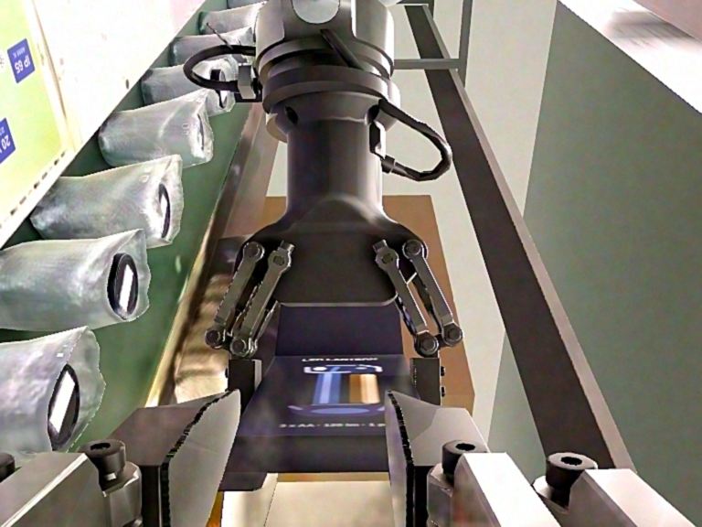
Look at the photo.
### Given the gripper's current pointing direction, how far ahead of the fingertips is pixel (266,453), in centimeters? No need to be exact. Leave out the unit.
6

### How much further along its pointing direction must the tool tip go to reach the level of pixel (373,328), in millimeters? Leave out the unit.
241

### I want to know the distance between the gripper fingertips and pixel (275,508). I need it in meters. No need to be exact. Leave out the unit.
0.22

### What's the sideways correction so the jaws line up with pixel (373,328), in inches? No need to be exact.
right by 1

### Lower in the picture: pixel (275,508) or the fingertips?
Pixel (275,508)

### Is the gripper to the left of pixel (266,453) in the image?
No

